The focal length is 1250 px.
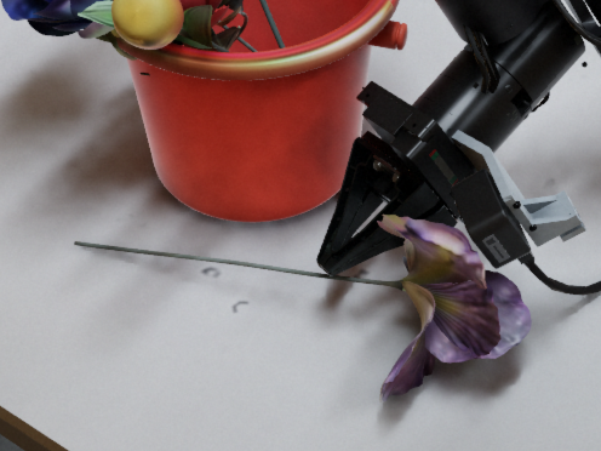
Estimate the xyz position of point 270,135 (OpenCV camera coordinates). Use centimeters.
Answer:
(-1.9, -5.7, 78.7)

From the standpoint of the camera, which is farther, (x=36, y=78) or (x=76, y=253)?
(x=36, y=78)

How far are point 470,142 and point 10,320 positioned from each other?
315 mm

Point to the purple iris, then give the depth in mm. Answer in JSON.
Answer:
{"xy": [474, 325], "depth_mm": 713}

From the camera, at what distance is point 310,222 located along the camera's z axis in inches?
33.69

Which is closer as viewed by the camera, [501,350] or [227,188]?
[501,350]

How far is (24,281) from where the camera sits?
82.4 cm

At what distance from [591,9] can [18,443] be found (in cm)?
44.4

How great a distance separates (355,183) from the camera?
2.506ft

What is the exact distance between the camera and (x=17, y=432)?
0.781m

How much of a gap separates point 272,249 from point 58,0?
0.229 metres

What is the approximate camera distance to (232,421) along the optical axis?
29.26 inches

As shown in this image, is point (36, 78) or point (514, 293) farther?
point (36, 78)

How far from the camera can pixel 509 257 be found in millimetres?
697

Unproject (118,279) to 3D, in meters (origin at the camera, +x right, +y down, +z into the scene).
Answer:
(-0.120, 0.035, 0.823)

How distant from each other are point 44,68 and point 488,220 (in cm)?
44.1

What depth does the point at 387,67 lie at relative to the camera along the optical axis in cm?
96.9

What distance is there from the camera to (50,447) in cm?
74.7
